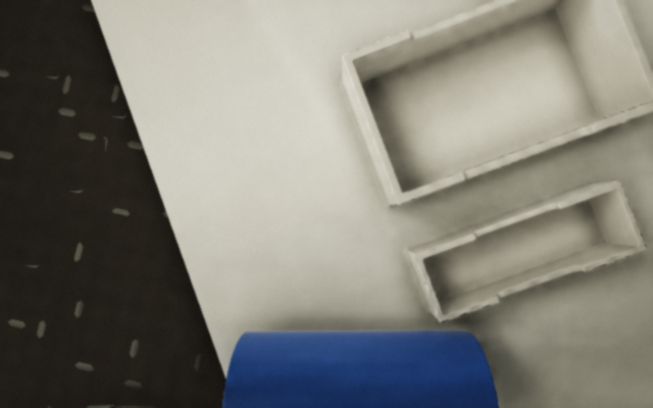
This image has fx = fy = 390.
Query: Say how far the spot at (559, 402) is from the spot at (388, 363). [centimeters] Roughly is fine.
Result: 6 centimetres.
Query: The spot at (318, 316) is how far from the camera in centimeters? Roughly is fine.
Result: 11 centimetres.
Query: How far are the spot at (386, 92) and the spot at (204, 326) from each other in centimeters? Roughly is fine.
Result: 9 centimetres.
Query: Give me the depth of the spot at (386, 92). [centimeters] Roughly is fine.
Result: 11 centimetres.
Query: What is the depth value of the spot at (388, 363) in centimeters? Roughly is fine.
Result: 9 centimetres.
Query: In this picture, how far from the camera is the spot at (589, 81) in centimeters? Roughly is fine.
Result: 11 centimetres.
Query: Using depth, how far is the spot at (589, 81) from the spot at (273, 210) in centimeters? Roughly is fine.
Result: 10 centimetres.
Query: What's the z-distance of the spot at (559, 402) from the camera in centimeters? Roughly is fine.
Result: 11 centimetres.
